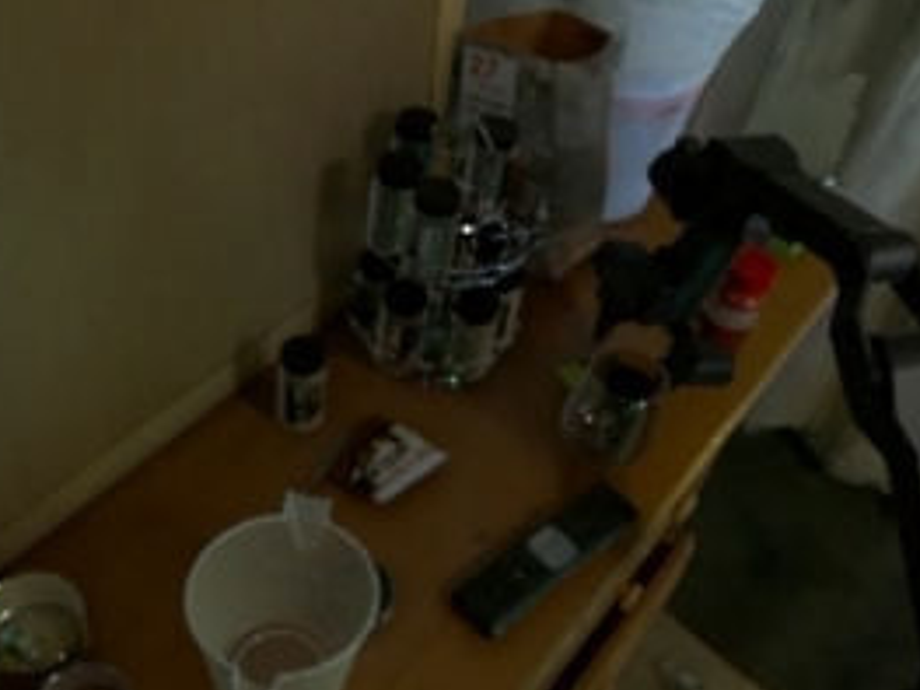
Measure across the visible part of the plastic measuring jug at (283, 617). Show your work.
True size ≈ 13.4 cm
Opposite edges: (210, 665), (370, 562)
Apparent size = √((370 - 210)² + (665 - 562)²) = 190 px
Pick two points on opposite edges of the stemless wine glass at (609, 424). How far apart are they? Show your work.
True size ≈ 11.6 cm
Opposite edges: (598, 469), (629, 347)
Apparent size = √((629 - 598)² + (469 - 347)²) = 126 px
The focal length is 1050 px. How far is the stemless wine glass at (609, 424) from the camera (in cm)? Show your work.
Distance = focal length × true size / apparent size = 1050 × 11.6 / 126 = 96.7 cm
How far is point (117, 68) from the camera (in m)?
0.718
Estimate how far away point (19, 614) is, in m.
0.835
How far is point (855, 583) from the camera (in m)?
2.009
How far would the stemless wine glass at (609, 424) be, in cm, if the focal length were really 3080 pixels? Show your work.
Distance = focal length × true size / apparent size = 3080 × 11.6 / 126 = 283.6 cm
